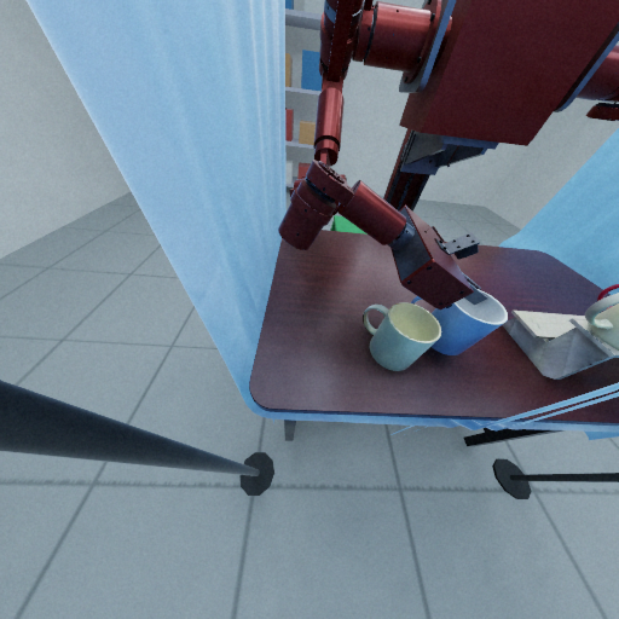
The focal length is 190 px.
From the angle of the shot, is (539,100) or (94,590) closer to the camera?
(539,100)

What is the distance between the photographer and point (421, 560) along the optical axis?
669 millimetres

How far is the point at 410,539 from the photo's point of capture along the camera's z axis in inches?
27.49

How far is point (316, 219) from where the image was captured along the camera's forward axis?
0.238 metres

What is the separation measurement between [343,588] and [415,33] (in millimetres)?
1502

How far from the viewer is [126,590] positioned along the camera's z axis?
578mm

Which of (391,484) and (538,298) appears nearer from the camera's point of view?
(538,298)

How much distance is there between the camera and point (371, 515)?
28.76 inches

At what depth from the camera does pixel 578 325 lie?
0.313 meters

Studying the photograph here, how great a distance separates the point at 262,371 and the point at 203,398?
2.762ft

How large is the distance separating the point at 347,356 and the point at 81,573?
1.096 meters

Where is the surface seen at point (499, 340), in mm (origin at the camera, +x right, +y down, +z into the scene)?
(418, 68, 417)

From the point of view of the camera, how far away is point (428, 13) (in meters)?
0.390

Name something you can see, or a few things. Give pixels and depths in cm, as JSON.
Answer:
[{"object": "mug", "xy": [389, 346], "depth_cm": 30.9}]

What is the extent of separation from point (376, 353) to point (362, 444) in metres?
0.774

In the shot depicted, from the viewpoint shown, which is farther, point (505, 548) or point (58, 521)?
point (505, 548)

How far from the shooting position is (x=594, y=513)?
79.3 cm

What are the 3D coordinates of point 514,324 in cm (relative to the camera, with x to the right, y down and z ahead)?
(45.6, 3.4, 42.3)
